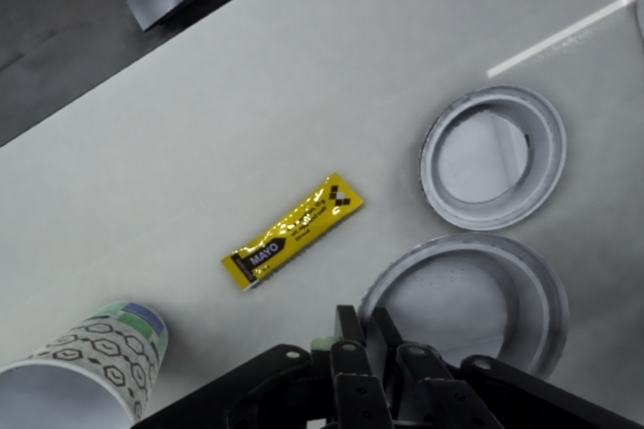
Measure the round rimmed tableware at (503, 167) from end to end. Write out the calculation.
Real size ≈ 9.1 cm
Endpoints: (446, 110), (540, 204)
Size in the image = √((540 − 446)² + (204 − 110)²) = 133 px
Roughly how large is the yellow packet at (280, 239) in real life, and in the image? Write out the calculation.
Real size ≈ 11.0 cm
Endpoints: (232, 277), (349, 186)
Size in the image = √((349 − 232)² + (277 − 186)²) = 148 px
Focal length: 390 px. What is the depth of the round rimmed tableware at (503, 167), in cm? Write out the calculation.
Depth = focal length × real size ÷ size in the image = 390 × 9.1 ÷ 133 = 26.7 cm
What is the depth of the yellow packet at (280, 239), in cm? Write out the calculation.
Depth = focal length × real size ÷ size in the image = 390 × 11.0 ÷ 148 = 29.0 cm
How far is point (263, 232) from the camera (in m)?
0.29
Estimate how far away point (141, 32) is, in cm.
99.9
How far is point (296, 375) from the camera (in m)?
0.11
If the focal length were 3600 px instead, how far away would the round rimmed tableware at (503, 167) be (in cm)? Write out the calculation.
Depth = focal length × real size ÷ size in the image = 3600 × 9.1 ÷ 133 = 246.3 cm
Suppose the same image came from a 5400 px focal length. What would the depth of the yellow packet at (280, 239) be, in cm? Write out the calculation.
Depth = focal length × real size ÷ size in the image = 5400 × 11.0 ÷ 148 = 401.4 cm
